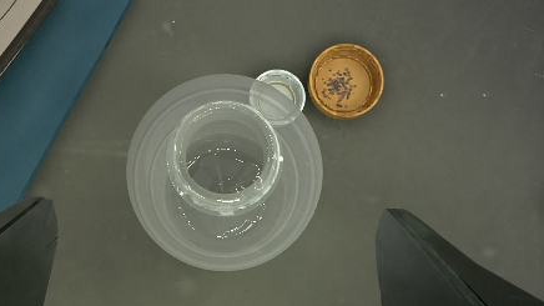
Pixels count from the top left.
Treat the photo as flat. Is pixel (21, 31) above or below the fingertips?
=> Above.
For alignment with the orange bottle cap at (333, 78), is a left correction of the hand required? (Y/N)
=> N.
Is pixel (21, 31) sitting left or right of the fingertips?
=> Left.
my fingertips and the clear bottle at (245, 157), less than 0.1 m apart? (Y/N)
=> N.
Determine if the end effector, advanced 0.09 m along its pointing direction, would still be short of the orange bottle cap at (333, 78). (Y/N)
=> Y.
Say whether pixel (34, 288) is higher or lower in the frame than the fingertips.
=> Lower.
